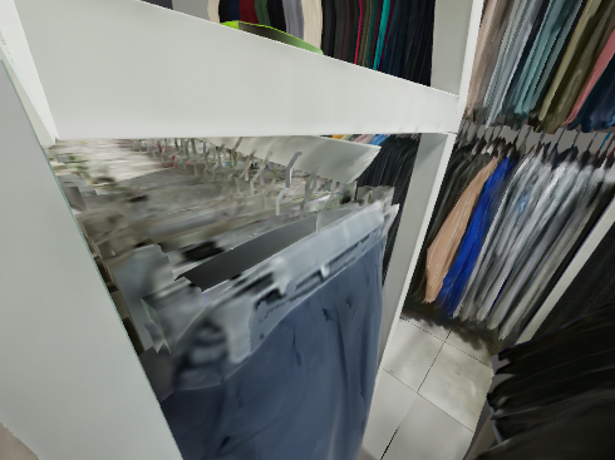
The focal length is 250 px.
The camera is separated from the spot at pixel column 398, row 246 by 37.1 cm.
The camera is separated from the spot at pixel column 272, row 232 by 20.9 cm.
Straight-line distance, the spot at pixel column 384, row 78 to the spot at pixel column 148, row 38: 12.8 cm.
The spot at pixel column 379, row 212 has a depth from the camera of 31.2 cm.
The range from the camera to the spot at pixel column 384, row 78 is 15.8 cm.
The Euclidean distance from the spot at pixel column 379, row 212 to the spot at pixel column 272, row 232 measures 16.0 cm.
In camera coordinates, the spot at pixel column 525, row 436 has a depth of 26.8 cm.
